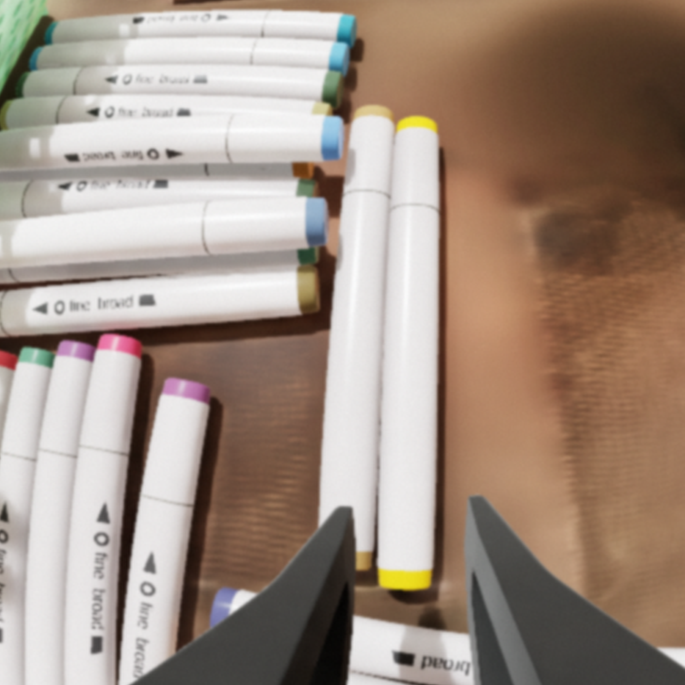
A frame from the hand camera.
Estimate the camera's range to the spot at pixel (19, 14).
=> It's 191 millimetres away.
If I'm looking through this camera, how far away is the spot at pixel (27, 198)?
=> Depth: 195 millimetres.
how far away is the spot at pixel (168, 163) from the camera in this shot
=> The camera is 187 millimetres from the spot at pixel (168, 163).
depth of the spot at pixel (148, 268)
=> The camera is 186 millimetres from the spot at pixel (148, 268).
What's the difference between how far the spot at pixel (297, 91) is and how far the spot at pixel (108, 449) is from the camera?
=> The gap is 31 millimetres.
